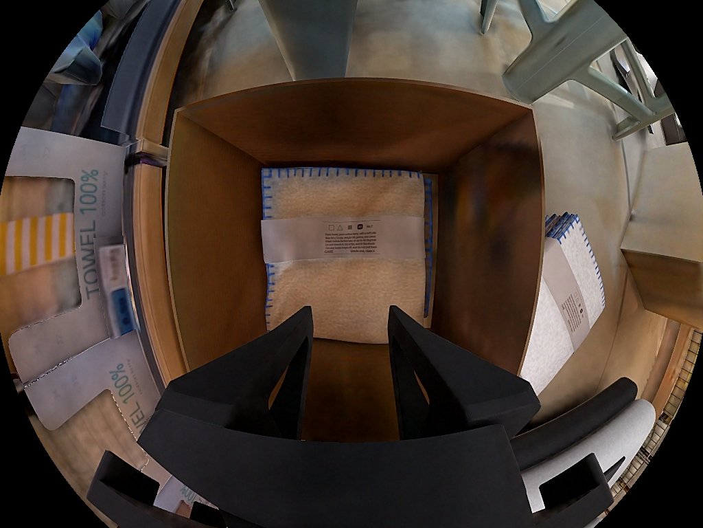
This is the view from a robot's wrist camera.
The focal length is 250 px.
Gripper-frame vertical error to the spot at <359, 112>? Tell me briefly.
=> It's 0.096 m up.
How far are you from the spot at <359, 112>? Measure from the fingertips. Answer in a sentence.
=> The spot at <359, 112> is located 0.118 m from the end effector's fingertips.
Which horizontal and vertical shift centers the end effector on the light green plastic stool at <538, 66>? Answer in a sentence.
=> Along its own axes, the gripper should go toward the light green plastic stool at <538, 66> by 0.244 m right and 0.221 m up.
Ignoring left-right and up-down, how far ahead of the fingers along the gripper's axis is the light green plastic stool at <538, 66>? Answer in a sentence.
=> The forward distance from the fingertips along the approach axis to the light green plastic stool at <538, 66> is 0.187 m.
